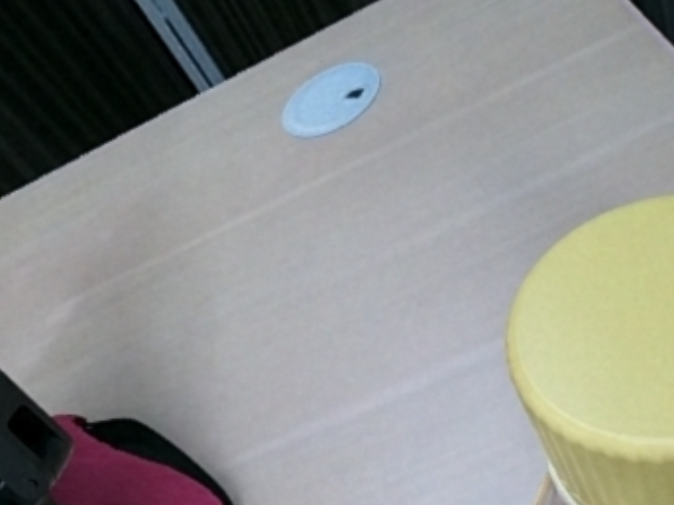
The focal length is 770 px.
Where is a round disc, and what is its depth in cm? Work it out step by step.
Position in the image: (344, 85)
Edges: (285, 122), (377, 76)
Apparent span = sqrt((377 - 285)**2 + (122 - 76)**2) = 103 px
True span ~ 7.0 cm
Distance = focal length * true span / apparent span = 770 * 7.0 / 103 = 52.3 cm
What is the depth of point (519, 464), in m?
0.313
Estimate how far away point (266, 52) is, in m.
0.888
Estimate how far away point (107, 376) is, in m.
0.448
